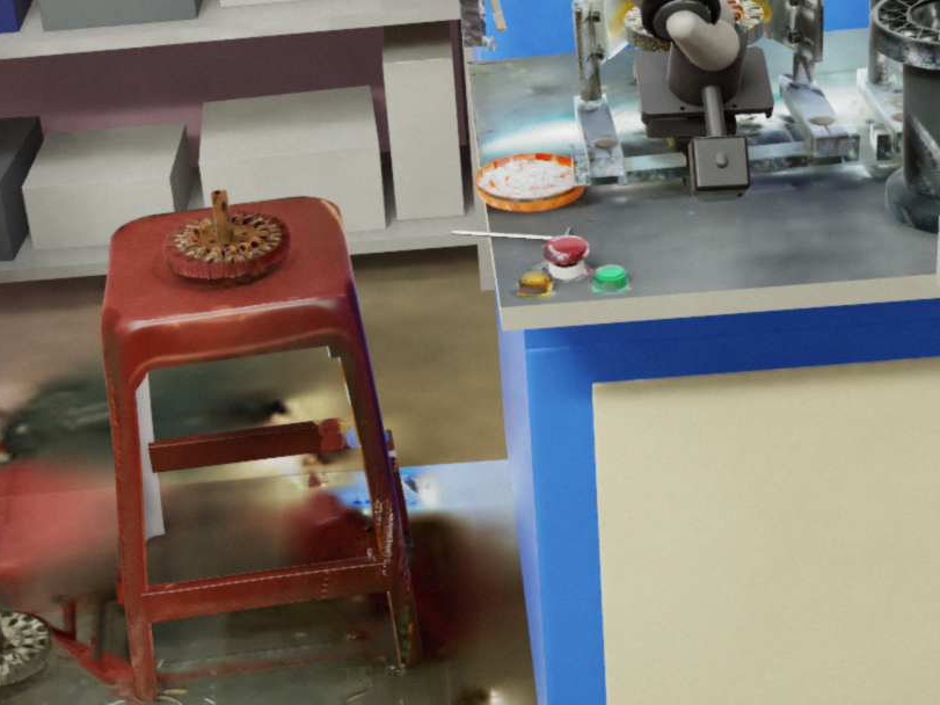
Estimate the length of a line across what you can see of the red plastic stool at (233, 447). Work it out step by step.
Actual size ≈ 33.1 cm
Endpoints: (114, 462), (383, 429)
Apparent size = √((383 − 114)² + (462 − 429)²) = 271 px
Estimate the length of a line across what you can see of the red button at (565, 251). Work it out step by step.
Actual size ≈ 3.8 cm
Endpoints: (542, 251), (588, 251)
Apparent size = 588 − 542 = 46 px
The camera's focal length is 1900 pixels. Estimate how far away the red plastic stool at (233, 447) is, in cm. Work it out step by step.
Distance = focal length × actual size / apparent size = 1900 × 33.1 / 271 = 232.1 cm
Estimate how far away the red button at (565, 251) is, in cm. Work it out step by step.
Distance = focal length × actual size / apparent size = 1900 × 3.8 / 46 = 157.0 cm
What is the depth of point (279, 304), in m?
2.259
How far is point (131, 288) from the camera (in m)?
2.343
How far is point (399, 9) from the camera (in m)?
3.183
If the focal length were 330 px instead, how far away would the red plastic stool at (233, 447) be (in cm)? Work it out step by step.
Distance = focal length × actual size / apparent size = 330 × 33.1 / 271 = 40.3 cm
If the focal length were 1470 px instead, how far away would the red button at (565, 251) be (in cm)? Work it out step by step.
Distance = focal length × actual size / apparent size = 1470 × 3.8 / 46 = 121.4 cm
